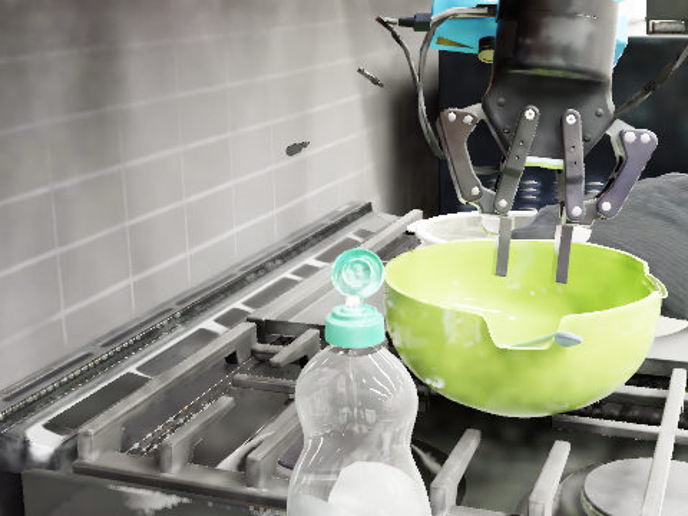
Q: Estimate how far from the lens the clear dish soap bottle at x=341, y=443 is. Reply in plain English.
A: Seen from the camera, the clear dish soap bottle at x=341, y=443 lies at a depth of 53.9 cm.
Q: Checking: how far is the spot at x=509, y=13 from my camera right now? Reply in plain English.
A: The spot at x=509, y=13 lies at roughly 66.7 cm from the camera.
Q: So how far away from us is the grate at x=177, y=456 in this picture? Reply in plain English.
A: Measured from the camera, the grate at x=177, y=456 is 68.0 cm away.
